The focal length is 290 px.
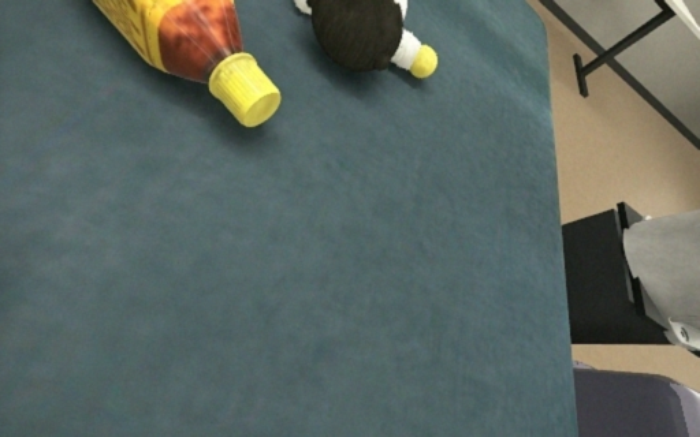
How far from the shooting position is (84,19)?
178 mm

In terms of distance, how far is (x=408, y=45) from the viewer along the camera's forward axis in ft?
0.908

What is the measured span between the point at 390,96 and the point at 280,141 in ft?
0.430

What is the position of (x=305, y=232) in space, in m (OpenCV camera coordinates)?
(-0.029, 0.009, 0.193)

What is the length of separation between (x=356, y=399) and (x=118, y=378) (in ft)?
0.389

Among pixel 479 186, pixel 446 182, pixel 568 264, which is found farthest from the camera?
pixel 568 264

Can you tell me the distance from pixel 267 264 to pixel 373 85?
7.83 inches

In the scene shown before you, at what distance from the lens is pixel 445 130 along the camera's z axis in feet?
0.991

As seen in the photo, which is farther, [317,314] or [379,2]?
[379,2]

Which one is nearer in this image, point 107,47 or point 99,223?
point 99,223

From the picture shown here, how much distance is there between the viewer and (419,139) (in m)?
0.278

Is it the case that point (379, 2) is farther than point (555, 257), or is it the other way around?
point (555, 257)

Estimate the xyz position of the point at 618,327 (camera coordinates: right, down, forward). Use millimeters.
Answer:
(376, 152, 408)

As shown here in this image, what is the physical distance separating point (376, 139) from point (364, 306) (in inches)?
5.54

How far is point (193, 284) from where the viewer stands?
154 millimetres

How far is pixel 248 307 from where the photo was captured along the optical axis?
0.161 m

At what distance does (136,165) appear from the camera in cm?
16.2

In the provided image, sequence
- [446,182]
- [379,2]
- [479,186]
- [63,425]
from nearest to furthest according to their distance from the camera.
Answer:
[63,425] → [379,2] → [446,182] → [479,186]

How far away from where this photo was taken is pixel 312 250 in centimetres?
19.0

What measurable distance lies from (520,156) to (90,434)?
0.421 meters

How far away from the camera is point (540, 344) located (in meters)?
0.253

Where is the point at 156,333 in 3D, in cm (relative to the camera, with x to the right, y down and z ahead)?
(-9.3, 5.6, 14.0)

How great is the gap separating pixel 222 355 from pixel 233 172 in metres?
0.106
